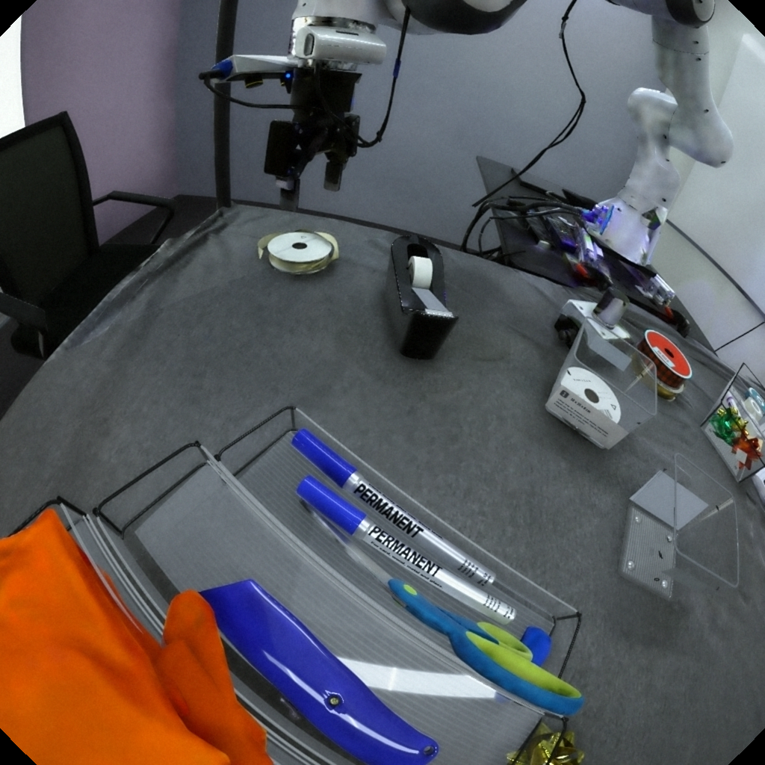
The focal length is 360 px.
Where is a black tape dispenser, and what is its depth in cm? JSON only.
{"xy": [409, 278], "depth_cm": 36.0}
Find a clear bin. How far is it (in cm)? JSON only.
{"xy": [691, 521], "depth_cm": 24.0}
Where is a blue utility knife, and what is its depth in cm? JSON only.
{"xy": [299, 654], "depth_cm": 12.6}
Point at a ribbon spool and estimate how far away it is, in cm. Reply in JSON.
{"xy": [287, 249], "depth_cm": 41.5}
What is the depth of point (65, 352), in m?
0.268
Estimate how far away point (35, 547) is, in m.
0.077
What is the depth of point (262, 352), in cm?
32.0
